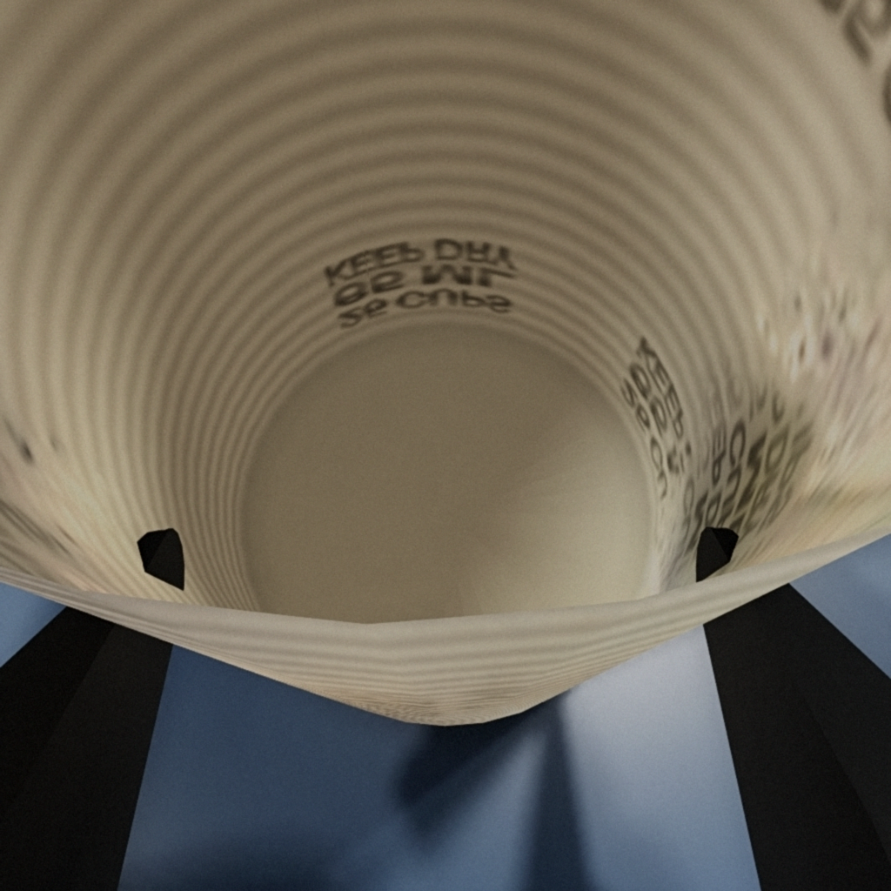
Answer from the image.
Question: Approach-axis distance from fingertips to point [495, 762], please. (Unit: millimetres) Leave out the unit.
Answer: 18

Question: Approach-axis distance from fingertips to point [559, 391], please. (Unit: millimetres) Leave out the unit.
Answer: 55

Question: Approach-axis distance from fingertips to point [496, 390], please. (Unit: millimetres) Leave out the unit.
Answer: 55

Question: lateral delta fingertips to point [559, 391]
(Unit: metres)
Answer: 0.016 to the right

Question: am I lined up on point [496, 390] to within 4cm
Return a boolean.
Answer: true

